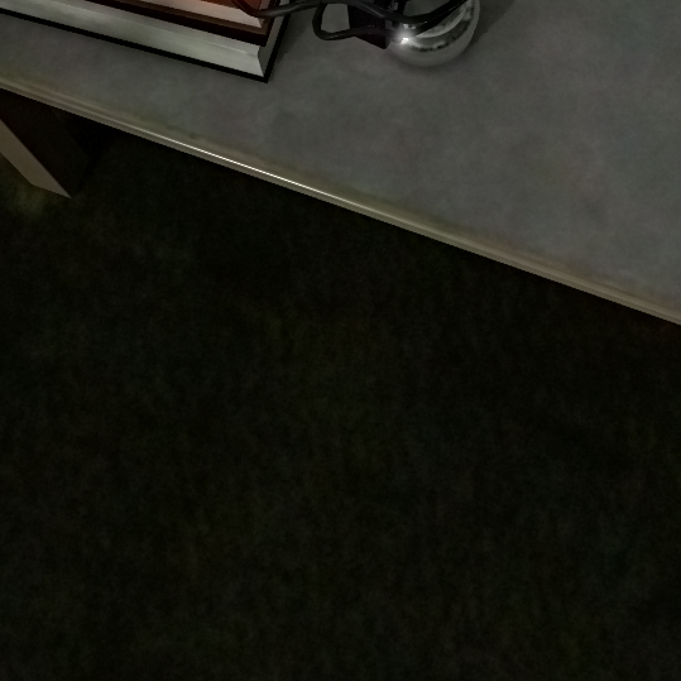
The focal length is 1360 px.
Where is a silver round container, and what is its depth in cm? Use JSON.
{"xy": [458, 37], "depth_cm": 100.9}
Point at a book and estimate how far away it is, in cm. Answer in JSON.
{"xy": [133, 27], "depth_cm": 101.0}
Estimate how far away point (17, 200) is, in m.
1.46
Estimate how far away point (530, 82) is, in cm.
104.5
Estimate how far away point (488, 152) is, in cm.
102.6
